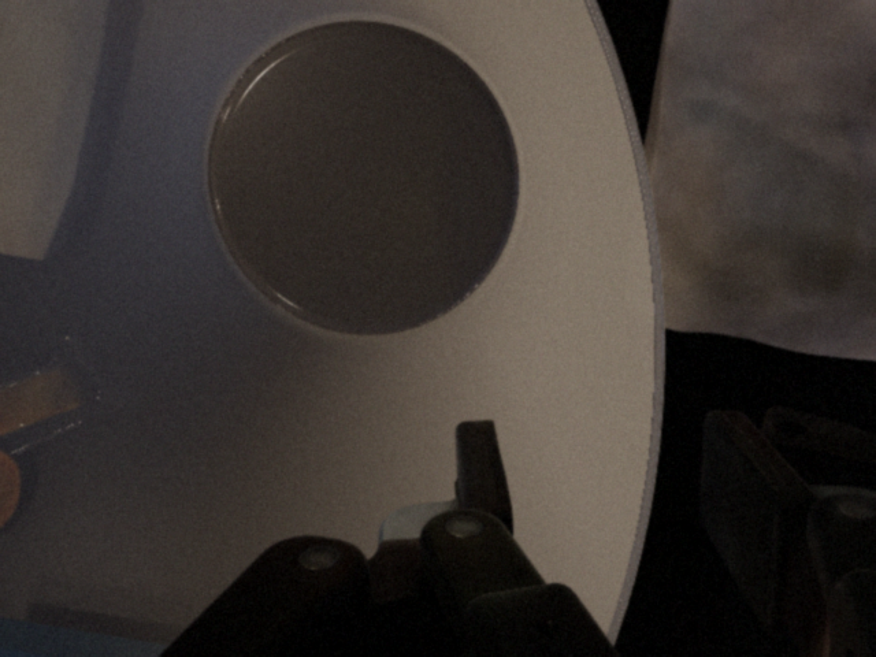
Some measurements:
finger-to-pixel (633, 6) gap ... 32.4 cm
left/right shift for pixel (843, 435) ... Right by 18.6 cm
forward reach from the gripper tips to pixel (860, 71) ... 26.6 cm
pixel (860, 71) left-right relation to gripper ... Right
tool tip to pixel (843, 435) along axis ... 29.0 cm
